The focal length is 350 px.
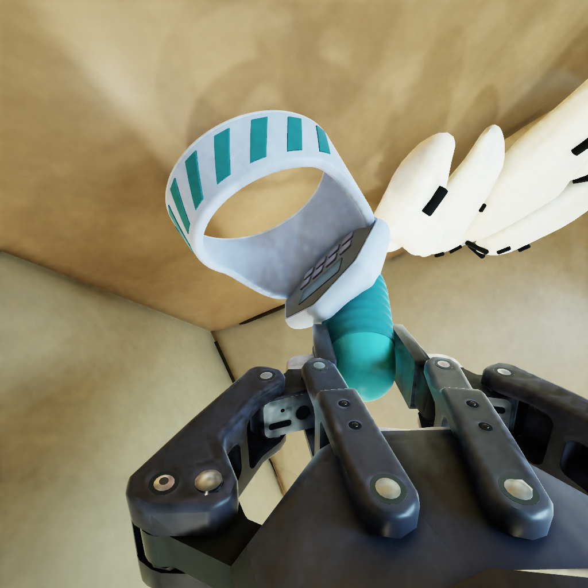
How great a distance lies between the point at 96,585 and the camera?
0.586 feet

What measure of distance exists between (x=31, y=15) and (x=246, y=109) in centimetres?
8.8

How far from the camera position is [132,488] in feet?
0.25

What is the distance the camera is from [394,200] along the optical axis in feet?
0.73

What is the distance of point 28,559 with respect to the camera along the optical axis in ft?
0.51

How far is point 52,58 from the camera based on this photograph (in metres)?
0.13

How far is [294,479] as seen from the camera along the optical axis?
1.527ft

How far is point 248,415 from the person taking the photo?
0.10 metres

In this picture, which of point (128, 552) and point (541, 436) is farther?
point (128, 552)

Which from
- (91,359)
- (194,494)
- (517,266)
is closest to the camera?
(194,494)

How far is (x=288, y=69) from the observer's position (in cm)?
16.8

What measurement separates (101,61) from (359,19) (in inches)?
4.39

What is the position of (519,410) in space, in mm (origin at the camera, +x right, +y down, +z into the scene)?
(78, 40, 122)

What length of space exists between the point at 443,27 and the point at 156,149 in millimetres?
158

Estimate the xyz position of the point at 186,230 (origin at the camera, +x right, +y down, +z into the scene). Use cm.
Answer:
(-4.7, -2.8, 15.7)

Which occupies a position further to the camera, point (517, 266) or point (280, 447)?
point (517, 266)

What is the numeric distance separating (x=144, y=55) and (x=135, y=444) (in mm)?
235
